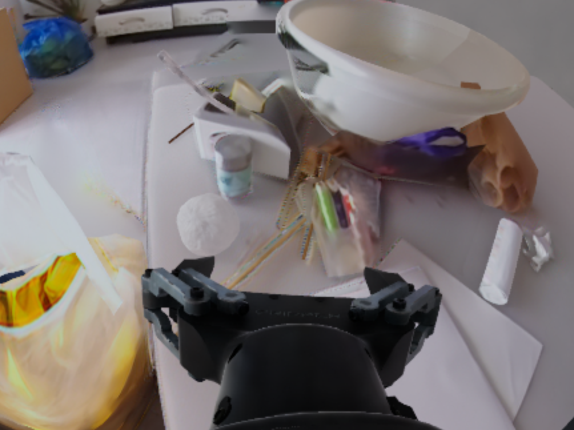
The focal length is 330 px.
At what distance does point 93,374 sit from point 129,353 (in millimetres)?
148

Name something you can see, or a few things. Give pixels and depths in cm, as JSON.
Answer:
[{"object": "white paper roll", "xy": [496, 276], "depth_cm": 33.9}, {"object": "open white plastic tub", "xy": [373, 47], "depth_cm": 64.4}, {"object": "white desk organiser", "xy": [272, 160], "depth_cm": 41.7}, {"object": "small white ball", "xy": [209, 236], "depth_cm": 32.6}, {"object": "white sheet", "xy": [508, 362], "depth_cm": 29.4}]

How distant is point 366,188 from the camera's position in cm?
43.8

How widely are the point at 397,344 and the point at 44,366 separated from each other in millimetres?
398

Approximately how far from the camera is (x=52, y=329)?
32.7cm

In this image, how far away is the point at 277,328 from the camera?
9.1cm

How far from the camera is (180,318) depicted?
0.11 meters

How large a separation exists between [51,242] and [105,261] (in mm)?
129

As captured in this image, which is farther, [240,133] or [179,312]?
[240,133]

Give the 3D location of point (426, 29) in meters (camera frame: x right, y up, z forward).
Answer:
(0.263, 0.344, 0.510)

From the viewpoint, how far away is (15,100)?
4.223 ft

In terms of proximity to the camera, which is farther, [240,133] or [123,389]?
[123,389]

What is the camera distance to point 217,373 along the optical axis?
0.335 feet

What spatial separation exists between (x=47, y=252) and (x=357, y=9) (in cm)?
64.9

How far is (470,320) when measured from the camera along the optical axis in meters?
0.33

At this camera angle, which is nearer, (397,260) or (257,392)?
(257,392)

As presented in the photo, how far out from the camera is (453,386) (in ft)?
0.91

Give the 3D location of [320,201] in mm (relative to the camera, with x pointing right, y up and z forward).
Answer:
(41, 16, 407)
